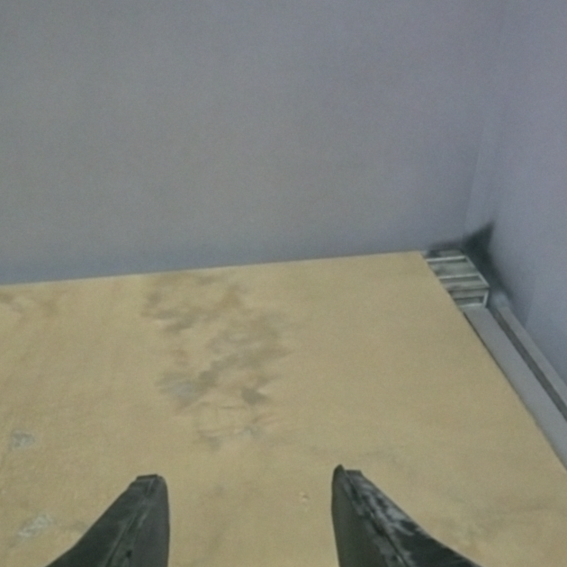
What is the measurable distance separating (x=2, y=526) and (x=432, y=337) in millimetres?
330

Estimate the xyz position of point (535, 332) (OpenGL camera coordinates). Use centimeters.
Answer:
(20.7, -4.0, -63.2)

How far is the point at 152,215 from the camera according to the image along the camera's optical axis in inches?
25.39

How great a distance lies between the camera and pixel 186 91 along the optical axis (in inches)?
23.16

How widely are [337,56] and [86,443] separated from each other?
0.35m

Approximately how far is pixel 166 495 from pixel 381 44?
0.52m

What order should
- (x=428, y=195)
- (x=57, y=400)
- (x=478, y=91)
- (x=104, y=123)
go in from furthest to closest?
(x=428, y=195) > (x=478, y=91) > (x=104, y=123) > (x=57, y=400)

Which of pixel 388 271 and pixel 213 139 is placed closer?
pixel 213 139

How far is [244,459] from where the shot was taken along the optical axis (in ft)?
1.57

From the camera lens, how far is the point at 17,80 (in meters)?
0.56

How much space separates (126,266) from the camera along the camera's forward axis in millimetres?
669

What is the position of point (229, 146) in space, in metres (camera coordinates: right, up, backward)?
(-0.045, 0.114, -0.623)

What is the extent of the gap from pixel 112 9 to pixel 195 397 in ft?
0.94

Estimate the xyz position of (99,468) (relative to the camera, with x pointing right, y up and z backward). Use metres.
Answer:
(-0.114, -0.114, -0.466)

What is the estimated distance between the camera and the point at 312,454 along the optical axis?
48.3 cm

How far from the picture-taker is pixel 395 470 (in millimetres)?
476

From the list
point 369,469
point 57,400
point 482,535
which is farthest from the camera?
point 57,400

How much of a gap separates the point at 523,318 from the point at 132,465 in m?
0.35

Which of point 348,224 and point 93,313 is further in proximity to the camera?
point 348,224

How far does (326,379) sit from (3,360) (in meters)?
0.23

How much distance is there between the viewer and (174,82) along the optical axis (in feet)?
1.91

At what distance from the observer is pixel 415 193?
687mm

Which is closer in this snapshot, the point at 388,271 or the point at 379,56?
the point at 379,56
